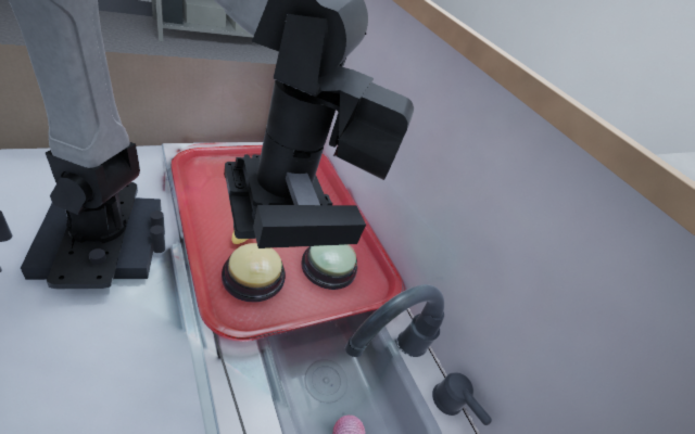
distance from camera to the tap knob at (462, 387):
47.9 cm
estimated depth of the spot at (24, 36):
35.6 cm
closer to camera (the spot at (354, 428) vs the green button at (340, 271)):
the spot at (354, 428)
